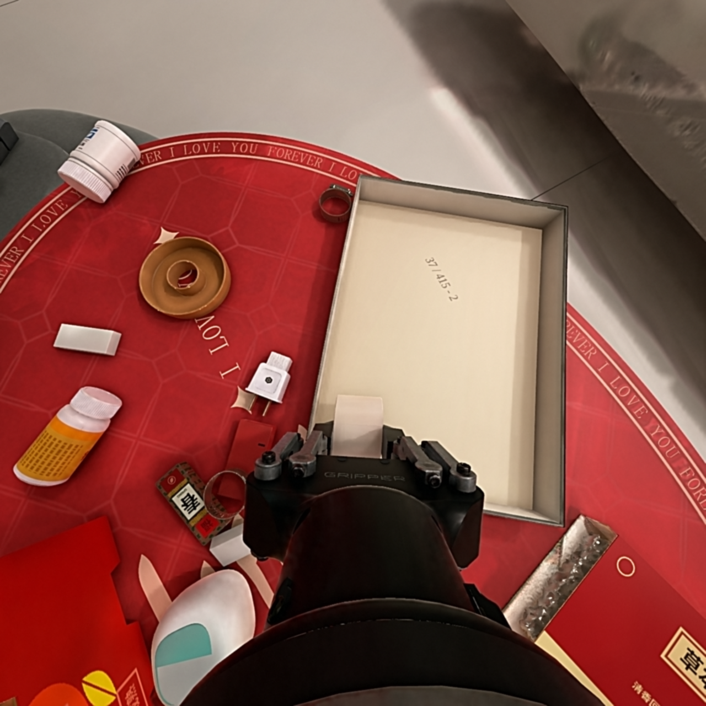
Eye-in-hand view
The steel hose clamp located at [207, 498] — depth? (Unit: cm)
23.1cm

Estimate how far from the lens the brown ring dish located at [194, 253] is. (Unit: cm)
30.1cm

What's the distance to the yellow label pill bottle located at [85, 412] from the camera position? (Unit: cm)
23.4cm

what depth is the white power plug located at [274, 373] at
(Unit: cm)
25.8cm

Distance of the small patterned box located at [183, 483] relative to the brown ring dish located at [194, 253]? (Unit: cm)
22.4cm

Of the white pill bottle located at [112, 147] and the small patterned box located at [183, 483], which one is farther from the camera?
The white pill bottle

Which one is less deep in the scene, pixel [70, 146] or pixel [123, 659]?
Pixel [123, 659]

